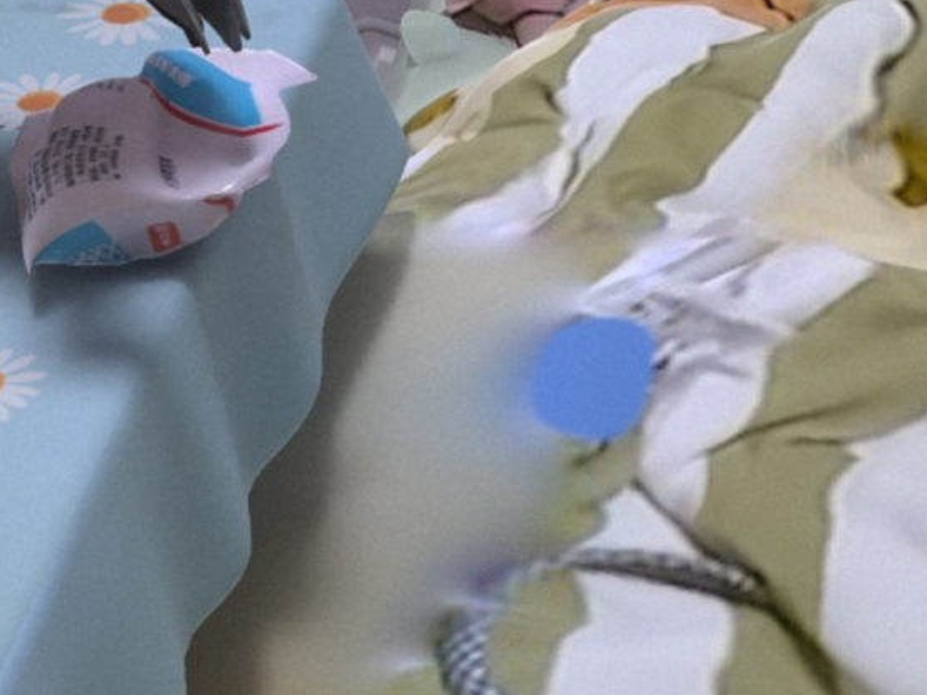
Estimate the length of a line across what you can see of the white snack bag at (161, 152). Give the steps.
Physical size ≈ 7.3 cm
Edges: (126, 77), (202, 238)
Apparent size = √((202 - 126)² + (238 - 77)²) = 178 px
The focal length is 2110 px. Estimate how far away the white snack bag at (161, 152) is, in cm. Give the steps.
Depth = focal length · physical size / apparent size = 2110 · 7.3 / 178 = 86.5 cm
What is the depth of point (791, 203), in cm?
117.4
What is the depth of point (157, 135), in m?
0.845
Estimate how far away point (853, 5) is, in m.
1.280
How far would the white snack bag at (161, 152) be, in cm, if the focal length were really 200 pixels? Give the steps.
Depth = focal length · physical size / apparent size = 200 · 7.3 / 178 = 8.2 cm
